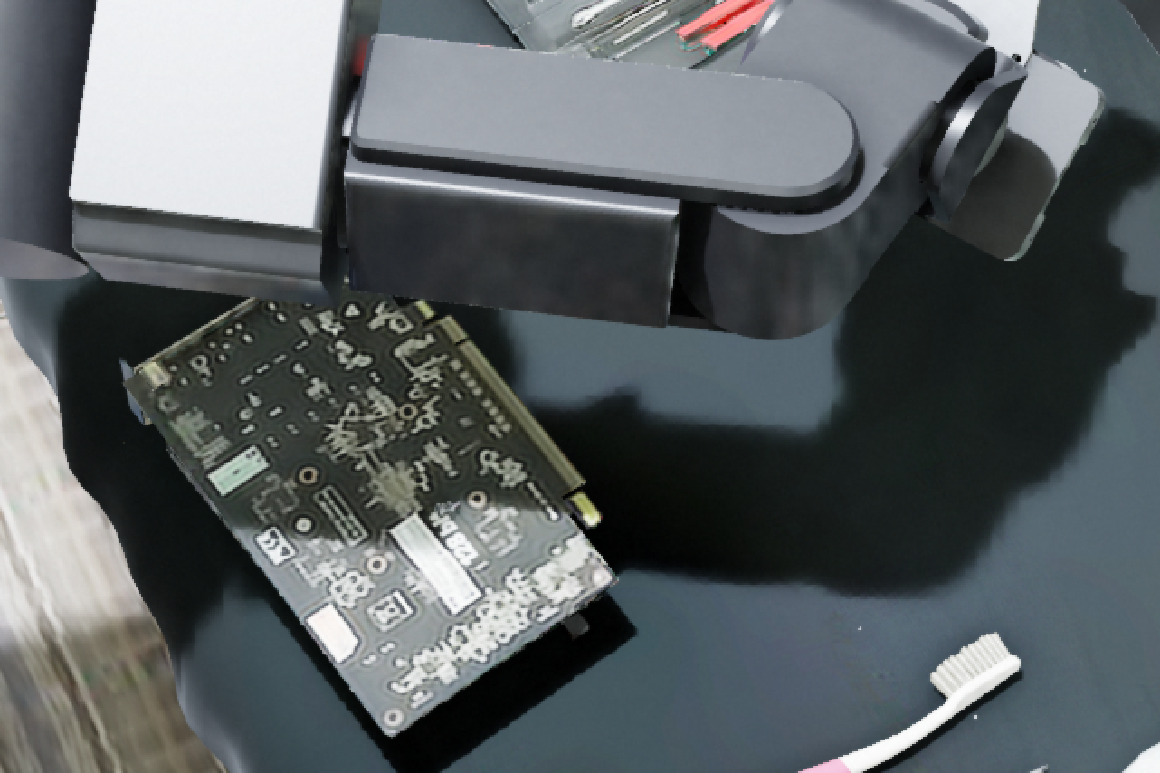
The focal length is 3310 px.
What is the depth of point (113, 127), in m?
0.989
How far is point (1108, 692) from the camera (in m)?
1.142
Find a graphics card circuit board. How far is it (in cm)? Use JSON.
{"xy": [277, 393], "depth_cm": 117.0}
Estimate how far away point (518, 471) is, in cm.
115.1
